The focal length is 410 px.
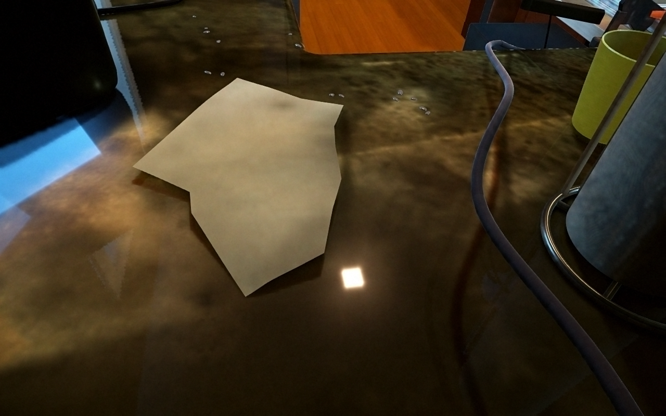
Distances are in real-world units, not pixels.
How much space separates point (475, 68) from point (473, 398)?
1.281 feet

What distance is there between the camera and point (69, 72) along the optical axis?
0.349 meters

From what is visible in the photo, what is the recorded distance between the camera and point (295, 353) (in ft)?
0.762

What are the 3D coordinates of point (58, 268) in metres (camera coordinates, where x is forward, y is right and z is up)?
(0.264, -0.175, -0.038)

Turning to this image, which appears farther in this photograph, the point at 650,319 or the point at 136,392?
the point at 650,319

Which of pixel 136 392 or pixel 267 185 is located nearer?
pixel 136 392

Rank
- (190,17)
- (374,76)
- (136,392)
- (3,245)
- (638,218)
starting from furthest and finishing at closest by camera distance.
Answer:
(190,17), (374,76), (3,245), (638,218), (136,392)

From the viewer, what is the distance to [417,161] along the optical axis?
1.181 ft

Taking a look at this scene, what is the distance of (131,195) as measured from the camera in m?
0.313

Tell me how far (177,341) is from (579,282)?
0.253 meters

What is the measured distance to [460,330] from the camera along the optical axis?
0.248 m

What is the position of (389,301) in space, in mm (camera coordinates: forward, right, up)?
(259, 35, -59)

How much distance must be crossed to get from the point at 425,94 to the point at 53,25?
339 millimetres

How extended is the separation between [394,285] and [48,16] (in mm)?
330

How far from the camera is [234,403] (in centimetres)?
21.2

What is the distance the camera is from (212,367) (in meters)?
0.224

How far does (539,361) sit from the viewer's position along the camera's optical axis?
9.31 inches
